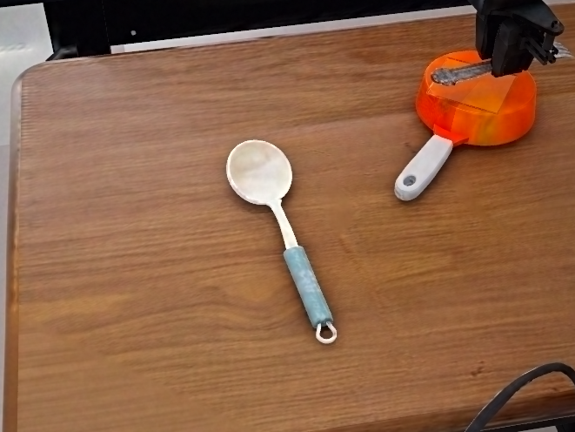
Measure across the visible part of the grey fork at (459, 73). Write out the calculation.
Physical size ≈ 4.7 cm
Endpoints: (430, 78), (491, 69)
Apparent size = √((491 - 430)² + (78 - 69)²) = 62 px
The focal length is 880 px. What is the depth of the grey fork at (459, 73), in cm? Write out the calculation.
Depth = focal length × physical size / apparent size = 880 × 4.7 / 62 = 66.7 cm
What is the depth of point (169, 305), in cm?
56.2
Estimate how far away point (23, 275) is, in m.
0.582
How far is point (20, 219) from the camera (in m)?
0.620
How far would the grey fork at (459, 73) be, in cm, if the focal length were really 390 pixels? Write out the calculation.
Depth = focal length × physical size / apparent size = 390 × 4.7 / 62 = 29.6 cm
